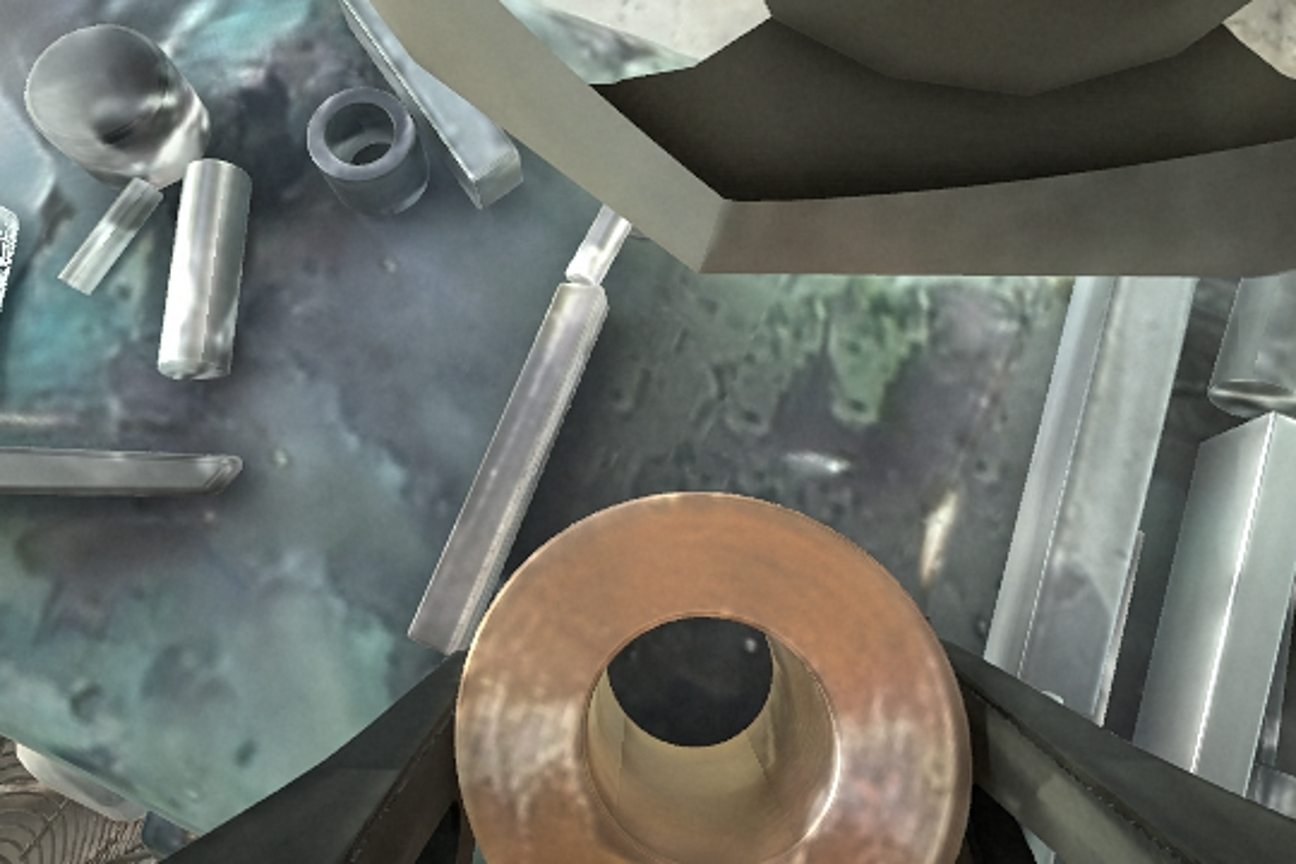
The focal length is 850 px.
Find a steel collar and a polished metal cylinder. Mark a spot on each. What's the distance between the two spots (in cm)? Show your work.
Steel collar: pixel (332, 157), depth ≈ 15.3 cm
Polished metal cylinder: pixel (205, 356), depth ≈ 14.9 cm
Offset across the image ≈ 4.2 cm
Depth offset = 15.3 - 14.9 = 0.4 cm
Total distance = sqrt(offset across the image^2 + depth offset^2) = sqrt(4.2^2 + 0.4^2) = 4.2 cm
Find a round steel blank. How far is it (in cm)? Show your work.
Location: (109, 87)
Opposite edges: (69, 156), (169, 57)
Apparent size = sqrt((169 - 69)^2 + (156 - 57)^2) = 141 px
Physical size ≈ 2.5 cm
Distance from the camera = focal length * physical size / apparent size = 850 * 2.5 / 141 = 15.1 cm
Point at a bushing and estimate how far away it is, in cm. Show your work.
Location: (860, 728)
Opposite edges: (460, 678), (954, 678)
Apparent size = 954 - 460 = 494 px
Physical size ≈ 5.1 cm
Distance from the camera = focal length * physical size / apparent size = 850 * 5.1 / 494 = 8.8 cm
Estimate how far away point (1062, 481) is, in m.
0.14
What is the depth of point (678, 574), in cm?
9.0
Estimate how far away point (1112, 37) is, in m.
0.02
